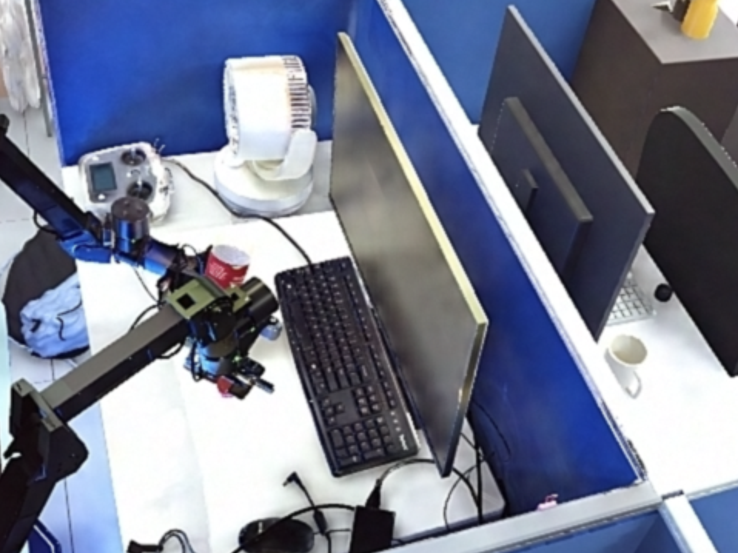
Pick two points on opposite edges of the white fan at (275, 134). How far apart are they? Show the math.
Real size ≈ 18.8 cm
Edges: (226, 130), (317, 139)
Size in the image = √((317 − 226)² + (139 − 130)²) = 91 px
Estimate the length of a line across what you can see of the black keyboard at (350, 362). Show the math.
Real size ≈ 15.8 cm
Edges: (298, 380), (386, 351)
Size in the image = √((386 − 298)² + (380 − 351)²) = 93 px
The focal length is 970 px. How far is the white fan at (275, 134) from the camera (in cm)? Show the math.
Depth = focal length × real size / size in the image = 970 × 18.8 / 91 = 200.4 cm
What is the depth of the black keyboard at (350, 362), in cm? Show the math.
Depth = focal length × real size / size in the image = 970 × 15.8 / 93 = 164.8 cm
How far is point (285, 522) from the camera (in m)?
1.450
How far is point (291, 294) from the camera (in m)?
1.766
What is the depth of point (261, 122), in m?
1.828
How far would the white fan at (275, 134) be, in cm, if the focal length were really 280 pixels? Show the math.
Depth = focal length × real size / size in the image = 280 × 18.8 / 91 = 57.8 cm
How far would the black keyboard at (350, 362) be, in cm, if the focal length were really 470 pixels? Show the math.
Depth = focal length × real size / size in the image = 470 × 15.8 / 93 = 79.8 cm
